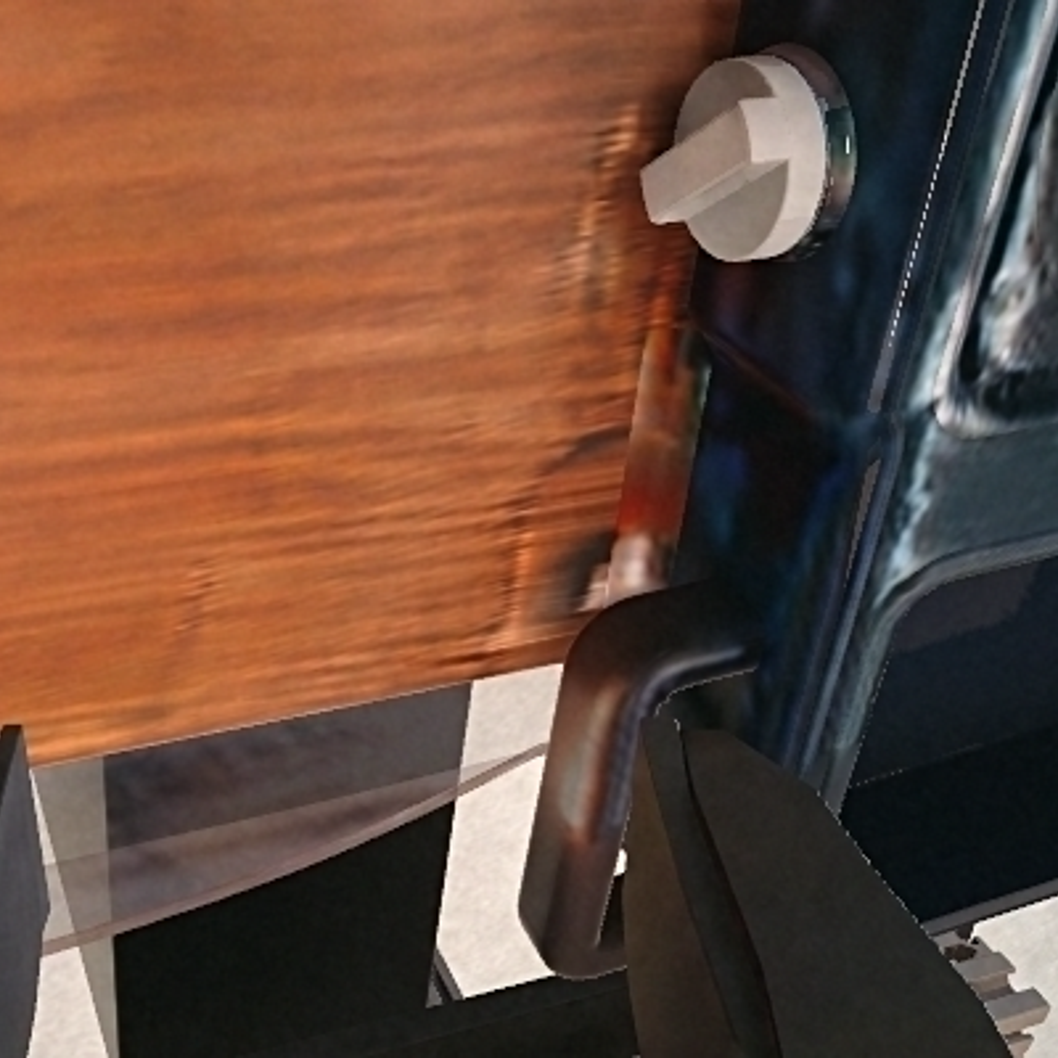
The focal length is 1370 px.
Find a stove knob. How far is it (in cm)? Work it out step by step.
Location: (768, 170)
Edges: (698, 241), (798, 74)
Size in pixels = sqrt((798 - 698)^2 + (241 - 74)^2) = 195 px
Real size ≈ 2.8 cm
Distance from the camera = focal length * real size / size in pixels = 1370 * 2.8 / 195 = 19.7 cm
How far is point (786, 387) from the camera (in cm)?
20.6
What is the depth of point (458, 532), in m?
0.237
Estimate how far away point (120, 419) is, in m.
0.202
